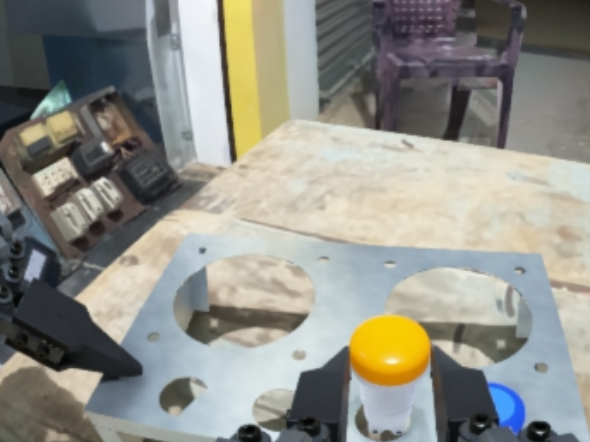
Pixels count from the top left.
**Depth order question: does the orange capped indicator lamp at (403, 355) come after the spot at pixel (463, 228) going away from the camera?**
no

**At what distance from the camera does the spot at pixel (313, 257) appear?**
0.285 m

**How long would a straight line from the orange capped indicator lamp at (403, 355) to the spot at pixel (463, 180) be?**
0.344 m

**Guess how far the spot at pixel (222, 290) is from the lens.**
0.364 m

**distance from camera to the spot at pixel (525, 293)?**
0.245 m

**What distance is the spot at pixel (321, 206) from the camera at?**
0.449 m

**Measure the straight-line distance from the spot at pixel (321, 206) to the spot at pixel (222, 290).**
0.128 m

